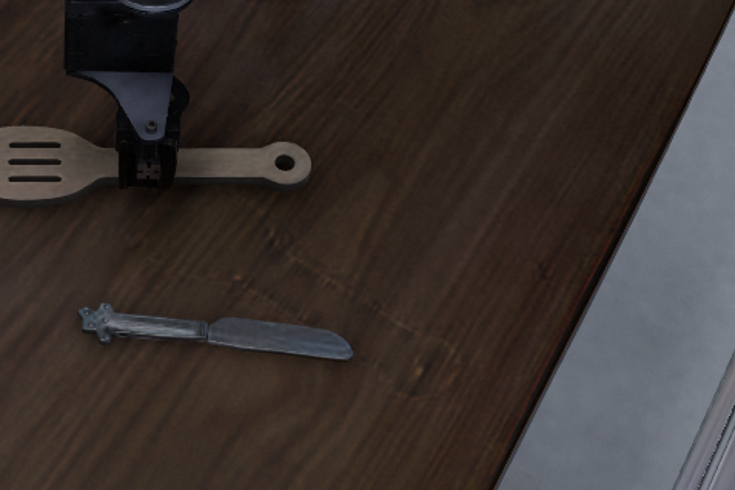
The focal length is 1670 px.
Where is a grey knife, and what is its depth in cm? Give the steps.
Position in the image: (268, 342)
Edge pixels: (81, 322), (346, 341)
Size in pixels = √((346 - 81)² + (341 - 322)²) = 266 px
Real size ≈ 11.6 cm
Distance = focal length · real size / size in pixels = 1670 · 11.6 / 266 = 72.8 cm
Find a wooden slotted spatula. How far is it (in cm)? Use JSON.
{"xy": [46, 171], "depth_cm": 77.7}
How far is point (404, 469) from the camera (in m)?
0.694
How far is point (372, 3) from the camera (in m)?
0.874
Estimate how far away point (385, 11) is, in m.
0.870
